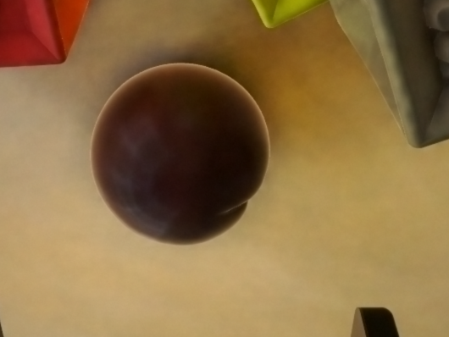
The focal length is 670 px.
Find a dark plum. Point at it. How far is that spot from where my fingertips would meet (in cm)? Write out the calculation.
Where the fingertips would meet: at (174, 299), depth ≈ 14.8 cm
Dark plum: at (172, 174), depth ≈ 17.4 cm
Ahead = object depth - fingertip depth = 17.4 - 14.8 = 2.6 cm
Right of the fingertips ≈ -0.2 cm
Down from the fingertips ≈ -2.7 cm
Total distance = sqrt(ahead^2 + right^2 + down^2) = sqrt(2.6^2 + (-0.2)^2 + (-2.7)^2) = 3.8 cm
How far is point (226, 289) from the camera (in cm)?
26.7
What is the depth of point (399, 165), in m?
0.234
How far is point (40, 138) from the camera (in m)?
0.227
